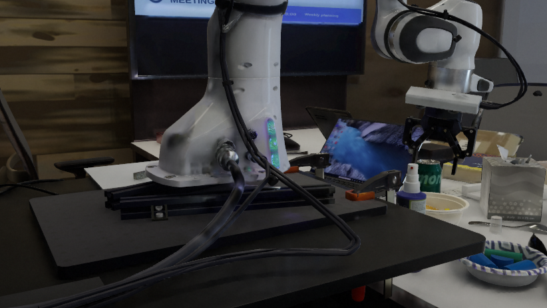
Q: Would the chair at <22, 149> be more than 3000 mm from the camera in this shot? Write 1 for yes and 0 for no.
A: 0
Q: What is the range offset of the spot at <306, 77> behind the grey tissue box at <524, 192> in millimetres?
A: 1527 mm
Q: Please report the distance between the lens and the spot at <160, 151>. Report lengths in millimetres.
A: 755 mm
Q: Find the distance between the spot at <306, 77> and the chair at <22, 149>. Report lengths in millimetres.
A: 1530 mm
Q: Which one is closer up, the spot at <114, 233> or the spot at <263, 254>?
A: the spot at <263, 254>
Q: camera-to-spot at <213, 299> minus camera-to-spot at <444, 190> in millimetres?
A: -972 mm
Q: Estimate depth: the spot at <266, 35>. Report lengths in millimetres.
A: 725 mm
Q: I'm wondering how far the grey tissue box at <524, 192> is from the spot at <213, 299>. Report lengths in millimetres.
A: 927 mm
